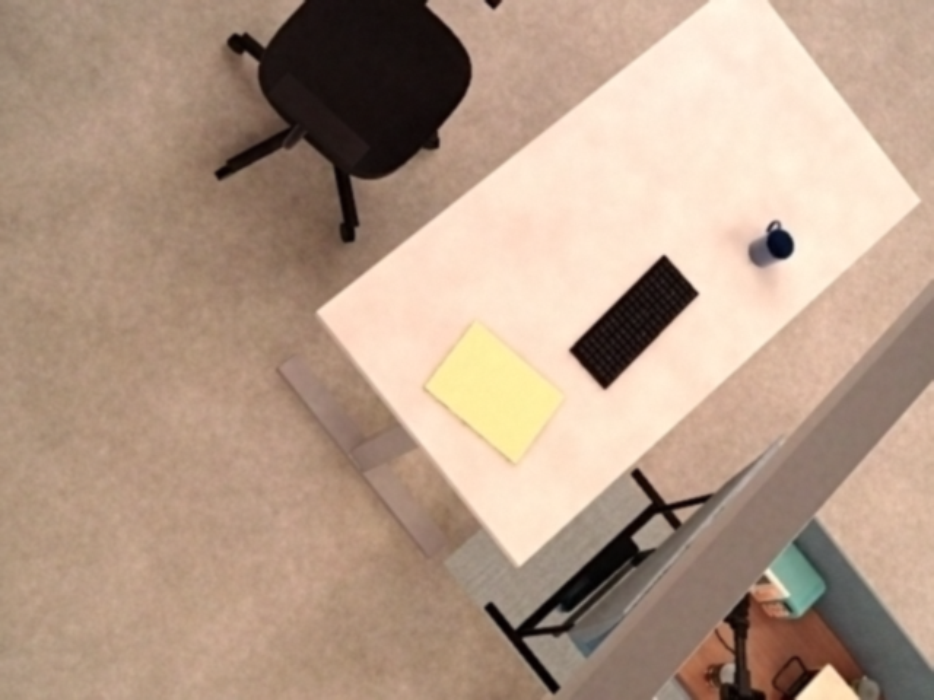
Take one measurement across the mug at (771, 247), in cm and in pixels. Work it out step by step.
Physical size ≈ 11.2 cm
Edges: (754, 264), (787, 233)
Size in the image = √((787 − 754)² + (264 − 233)²) = 45 px
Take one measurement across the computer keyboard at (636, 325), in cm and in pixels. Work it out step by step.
Physical size ≈ 12.8 cm
Edges: (615, 303), (652, 341)
Size in the image = √((652 − 615)² + (341 − 303)²) = 53 px
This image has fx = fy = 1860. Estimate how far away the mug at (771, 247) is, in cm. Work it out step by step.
Depth = focal length × physical size ÷ size in the image = 1860 × 11.2 ÷ 45 = 462.9 cm
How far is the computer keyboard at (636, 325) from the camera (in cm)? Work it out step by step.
Depth = focal length × physical size ÷ size in the image = 1860 × 12.8 ÷ 53 = 449.2 cm
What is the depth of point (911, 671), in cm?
442.4
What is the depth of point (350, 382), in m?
4.99
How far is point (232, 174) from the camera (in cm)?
498.0
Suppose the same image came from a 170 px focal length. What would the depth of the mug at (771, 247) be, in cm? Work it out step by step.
Depth = focal length × physical size ÷ size in the image = 170 × 11.2 ÷ 45 = 42.3 cm
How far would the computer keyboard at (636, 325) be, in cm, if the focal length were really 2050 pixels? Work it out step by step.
Depth = focal length × physical size ÷ size in the image = 2050 × 12.8 ÷ 53 = 495.1 cm
